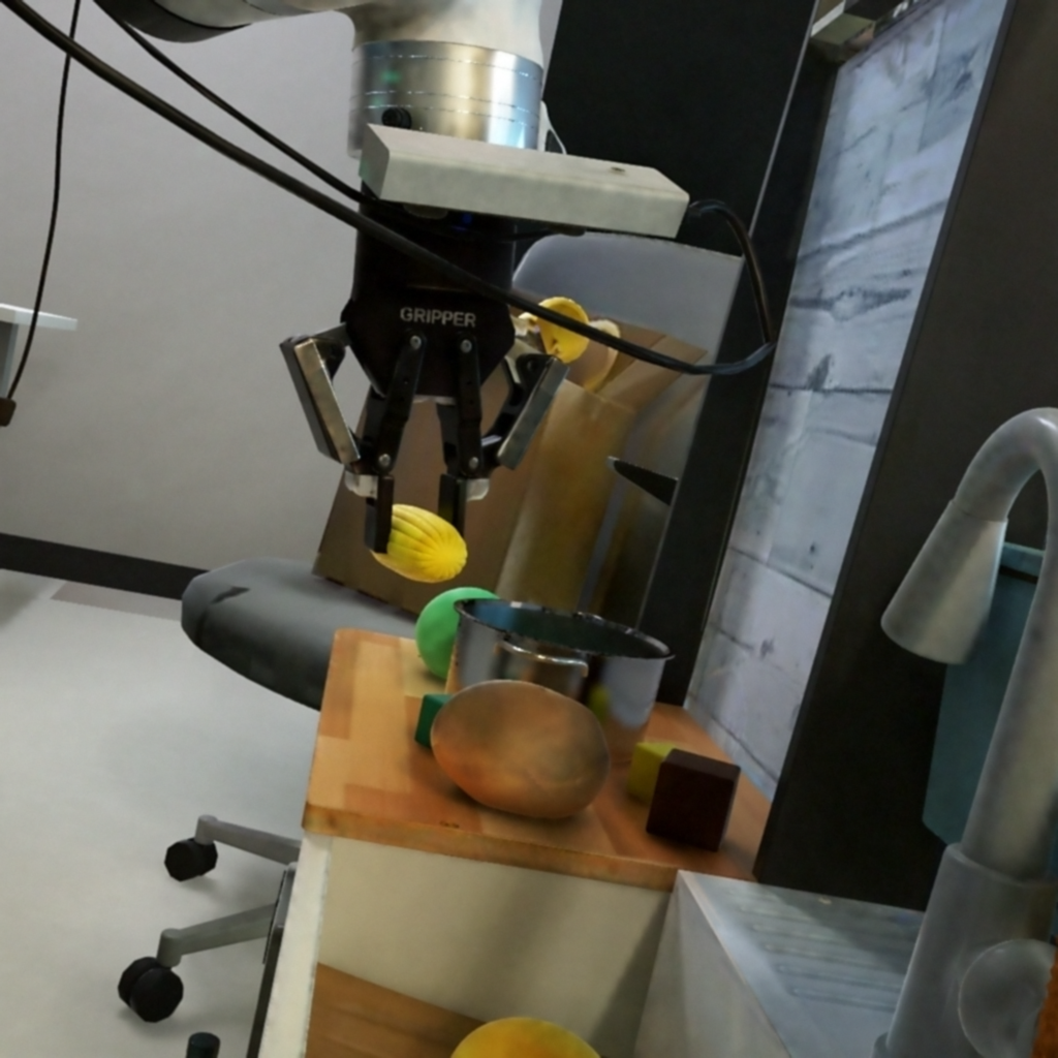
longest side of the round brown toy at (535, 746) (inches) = 3.3
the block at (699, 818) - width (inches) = 1.4
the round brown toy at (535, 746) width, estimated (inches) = 2.3
